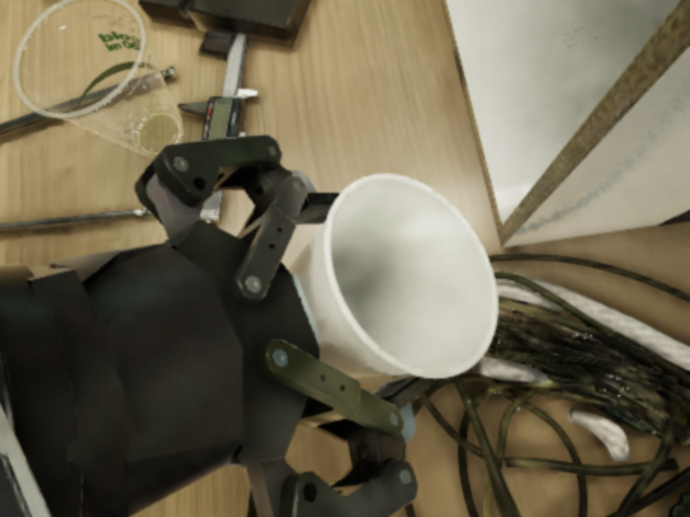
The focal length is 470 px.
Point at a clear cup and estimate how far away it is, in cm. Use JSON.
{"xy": [95, 91], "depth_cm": 37.2}
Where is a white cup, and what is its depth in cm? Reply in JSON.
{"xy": [428, 290], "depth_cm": 24.3}
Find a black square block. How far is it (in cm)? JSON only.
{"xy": [271, 12], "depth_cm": 39.4}
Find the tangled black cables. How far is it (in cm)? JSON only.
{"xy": [668, 404], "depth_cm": 27.9}
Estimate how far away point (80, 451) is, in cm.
9.2
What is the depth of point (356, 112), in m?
0.39
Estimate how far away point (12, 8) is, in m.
0.49
